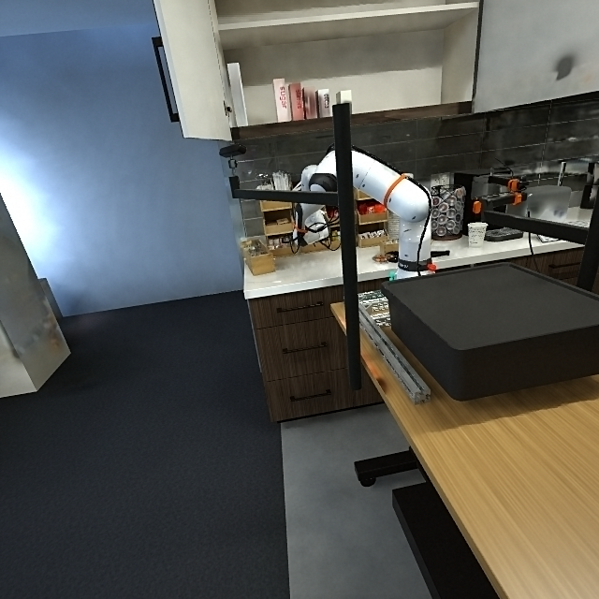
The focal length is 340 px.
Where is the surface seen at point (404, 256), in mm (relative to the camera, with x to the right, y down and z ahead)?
(379, -153, 1239)

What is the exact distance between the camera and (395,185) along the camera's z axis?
44.56 inches

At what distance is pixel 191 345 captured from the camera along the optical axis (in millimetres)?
2894

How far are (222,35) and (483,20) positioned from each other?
1125 mm

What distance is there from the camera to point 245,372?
8.067 ft

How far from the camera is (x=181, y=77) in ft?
3.233

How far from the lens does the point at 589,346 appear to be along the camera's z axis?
74.0cm

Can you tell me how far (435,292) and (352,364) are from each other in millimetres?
308

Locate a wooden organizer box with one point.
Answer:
[261, 257]

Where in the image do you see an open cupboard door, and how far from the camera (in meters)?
(186, 26), 1.069 meters

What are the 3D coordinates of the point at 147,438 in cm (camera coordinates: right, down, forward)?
(-86.8, 79.3, 196.6)

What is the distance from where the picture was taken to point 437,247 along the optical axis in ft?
5.844

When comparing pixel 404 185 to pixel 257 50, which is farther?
pixel 257 50

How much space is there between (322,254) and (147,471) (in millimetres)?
1450

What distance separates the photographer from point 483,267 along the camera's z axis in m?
1.075

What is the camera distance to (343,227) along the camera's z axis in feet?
2.749

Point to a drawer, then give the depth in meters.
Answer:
(306,388), 1.782 meters

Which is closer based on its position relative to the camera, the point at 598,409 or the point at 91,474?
the point at 598,409

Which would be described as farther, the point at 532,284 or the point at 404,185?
the point at 404,185

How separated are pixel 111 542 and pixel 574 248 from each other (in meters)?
2.485
